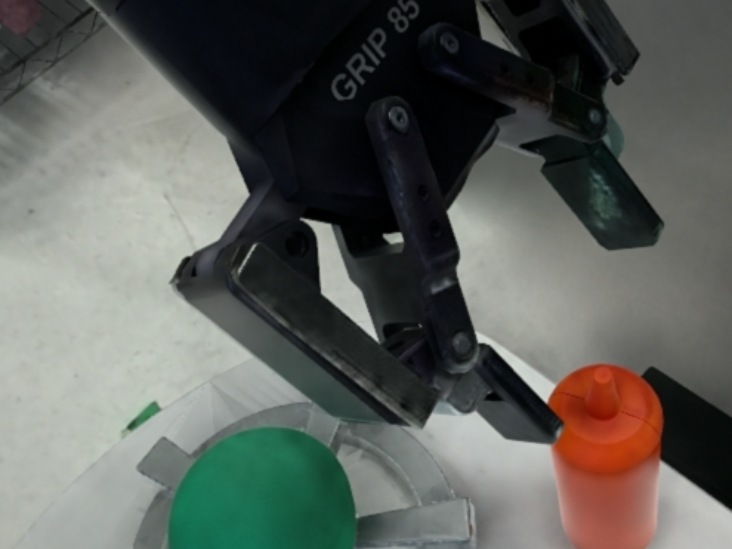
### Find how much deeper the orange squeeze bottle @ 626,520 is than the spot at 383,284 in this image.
0.069m

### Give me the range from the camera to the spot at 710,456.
0.783m

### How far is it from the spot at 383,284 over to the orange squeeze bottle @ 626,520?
0.132m

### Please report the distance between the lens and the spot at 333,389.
0.215m

